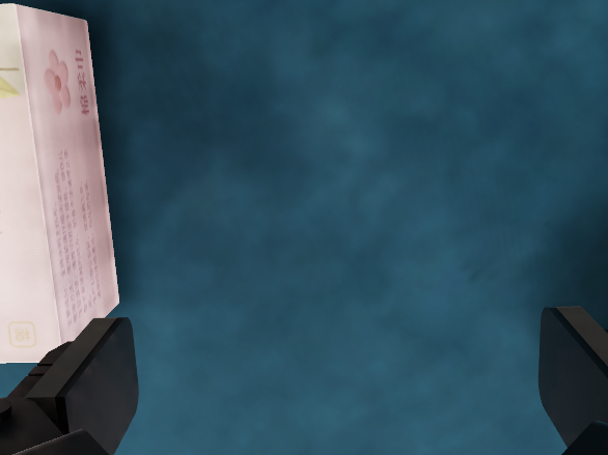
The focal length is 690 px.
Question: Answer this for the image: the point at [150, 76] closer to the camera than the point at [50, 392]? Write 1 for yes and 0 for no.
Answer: 0

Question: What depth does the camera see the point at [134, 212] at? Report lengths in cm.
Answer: 23.3 cm from the camera.

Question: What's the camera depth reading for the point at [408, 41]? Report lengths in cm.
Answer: I'd say 21.7 cm.

